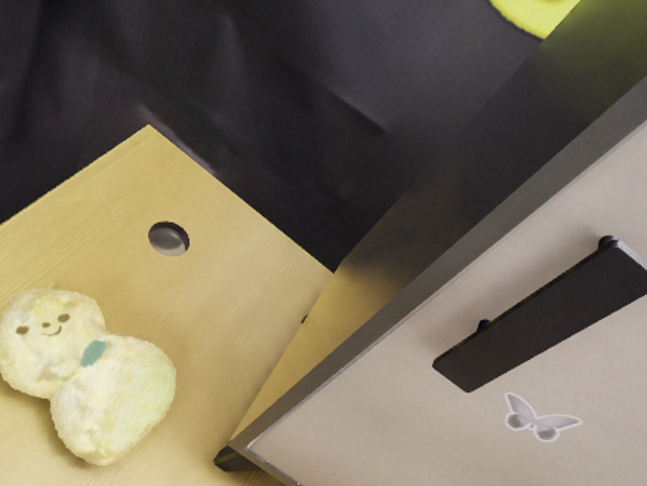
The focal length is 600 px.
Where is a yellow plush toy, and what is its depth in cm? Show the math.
Position in the image: (42, 357)
Opposite edges: (13, 297), (147, 432)
Size in the image = √((147 − 13)² + (432 − 297)²) = 190 px
Physical size ≈ 20.1 cm
Depth = focal length × physical size / size in the image = 600 × 20.1 / 190 = 63.5 cm
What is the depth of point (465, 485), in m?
0.51
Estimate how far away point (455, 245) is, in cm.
33.8
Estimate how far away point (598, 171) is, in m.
0.28
